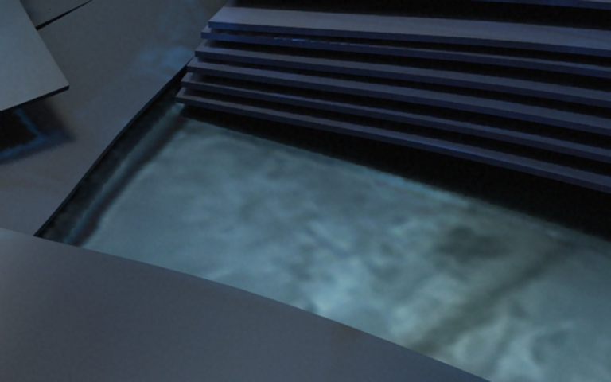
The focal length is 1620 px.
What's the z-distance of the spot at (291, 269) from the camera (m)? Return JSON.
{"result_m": 0.380}

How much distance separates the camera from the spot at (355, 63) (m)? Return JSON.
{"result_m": 0.403}

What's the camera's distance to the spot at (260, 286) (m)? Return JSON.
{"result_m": 0.374}

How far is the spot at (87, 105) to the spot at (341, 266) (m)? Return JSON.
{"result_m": 0.076}

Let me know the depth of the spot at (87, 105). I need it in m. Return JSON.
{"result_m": 0.401}

